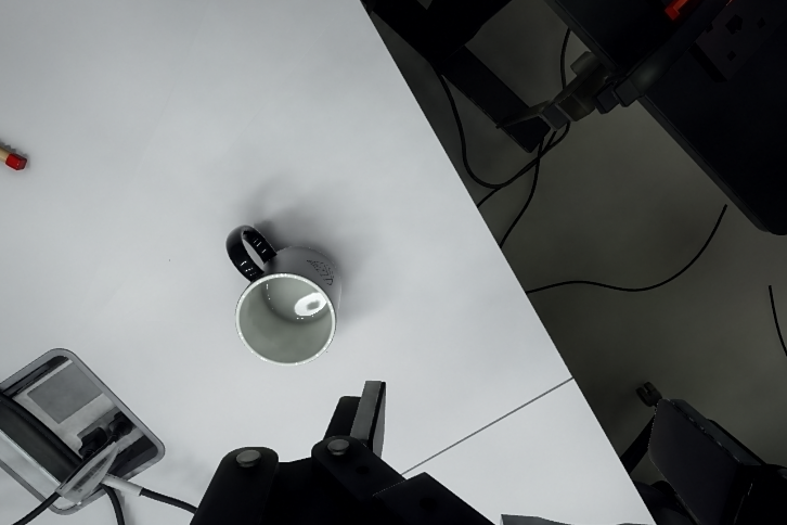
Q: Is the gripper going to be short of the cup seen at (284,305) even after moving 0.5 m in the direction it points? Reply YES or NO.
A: NO.
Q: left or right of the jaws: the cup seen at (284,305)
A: left
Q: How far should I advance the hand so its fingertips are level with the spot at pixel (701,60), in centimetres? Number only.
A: 21.5
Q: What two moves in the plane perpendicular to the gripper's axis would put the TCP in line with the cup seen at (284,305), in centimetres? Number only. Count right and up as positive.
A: (-16.9, -5.6)
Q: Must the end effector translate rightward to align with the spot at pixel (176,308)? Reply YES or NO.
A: NO.
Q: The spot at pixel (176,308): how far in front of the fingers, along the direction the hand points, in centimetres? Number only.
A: 30.6
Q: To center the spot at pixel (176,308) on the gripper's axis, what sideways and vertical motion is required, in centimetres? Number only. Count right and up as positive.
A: (-27.7, -5.8)
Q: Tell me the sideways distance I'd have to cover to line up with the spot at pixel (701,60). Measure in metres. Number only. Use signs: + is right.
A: 0.158
